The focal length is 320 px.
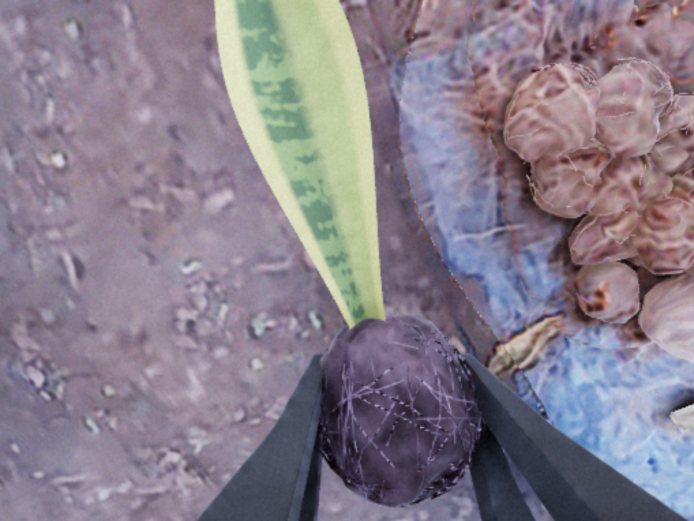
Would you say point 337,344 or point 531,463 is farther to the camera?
point 337,344

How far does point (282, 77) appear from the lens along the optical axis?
0.093 m

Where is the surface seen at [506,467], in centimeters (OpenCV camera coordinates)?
(4.1, 5.4, 8.1)

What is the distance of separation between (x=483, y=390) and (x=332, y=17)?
104mm

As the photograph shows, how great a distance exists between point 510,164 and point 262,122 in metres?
0.131

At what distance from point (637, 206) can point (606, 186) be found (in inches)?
0.69

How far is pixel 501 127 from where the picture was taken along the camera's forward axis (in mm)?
161

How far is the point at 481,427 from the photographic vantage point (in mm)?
87

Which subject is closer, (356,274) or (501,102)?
(356,274)

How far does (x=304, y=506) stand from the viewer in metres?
0.076

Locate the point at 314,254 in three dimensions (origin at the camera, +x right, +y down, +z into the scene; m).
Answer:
(-0.009, -0.001, 0.086)

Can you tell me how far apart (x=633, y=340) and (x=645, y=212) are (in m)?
0.081

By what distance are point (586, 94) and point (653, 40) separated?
56 millimetres

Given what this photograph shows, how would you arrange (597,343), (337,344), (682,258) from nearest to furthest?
(337,344)
(682,258)
(597,343)

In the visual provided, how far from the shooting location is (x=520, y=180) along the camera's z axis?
16.4 cm

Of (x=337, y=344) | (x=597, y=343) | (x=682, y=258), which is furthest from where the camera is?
(x=597, y=343)

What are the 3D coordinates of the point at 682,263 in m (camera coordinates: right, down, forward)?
(0.151, 0.002, 0.143)

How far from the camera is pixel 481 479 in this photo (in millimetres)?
81

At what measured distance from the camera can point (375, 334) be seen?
0.082 meters

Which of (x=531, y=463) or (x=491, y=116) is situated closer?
(x=531, y=463)

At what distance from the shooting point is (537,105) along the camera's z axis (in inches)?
5.53

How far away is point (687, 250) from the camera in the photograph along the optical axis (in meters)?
0.143
